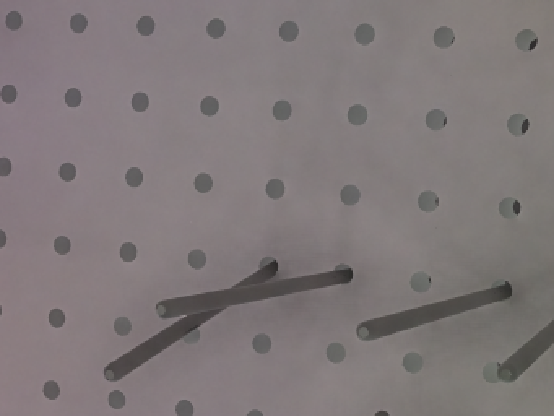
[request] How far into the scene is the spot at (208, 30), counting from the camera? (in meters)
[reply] 0.158
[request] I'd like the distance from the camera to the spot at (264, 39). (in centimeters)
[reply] 15.5
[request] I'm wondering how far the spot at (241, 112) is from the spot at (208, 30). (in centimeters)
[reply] 1.2
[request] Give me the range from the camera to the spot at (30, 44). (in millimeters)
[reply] 168
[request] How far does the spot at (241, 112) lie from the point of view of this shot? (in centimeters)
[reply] 15.6
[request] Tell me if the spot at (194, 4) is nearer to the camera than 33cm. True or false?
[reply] true
